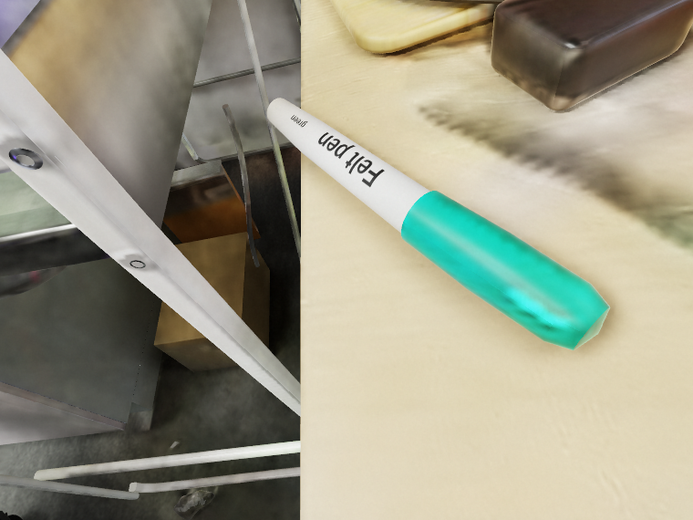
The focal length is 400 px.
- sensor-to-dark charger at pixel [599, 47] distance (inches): 4.9
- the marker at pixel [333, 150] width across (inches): 0.5
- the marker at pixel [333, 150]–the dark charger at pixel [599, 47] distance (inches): 3.5
